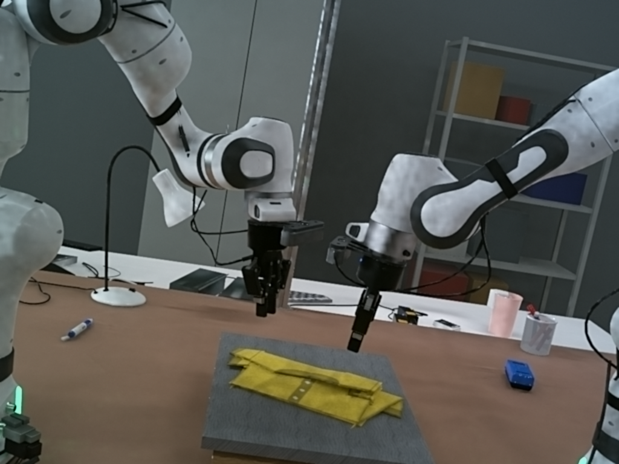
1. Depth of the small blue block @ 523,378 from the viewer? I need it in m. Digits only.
1.82
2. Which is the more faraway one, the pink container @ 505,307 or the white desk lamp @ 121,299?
pink container
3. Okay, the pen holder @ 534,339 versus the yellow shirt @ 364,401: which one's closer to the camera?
yellow shirt
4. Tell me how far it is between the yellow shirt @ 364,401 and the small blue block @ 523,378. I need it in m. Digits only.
0.65
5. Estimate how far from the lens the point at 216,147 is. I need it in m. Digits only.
1.28
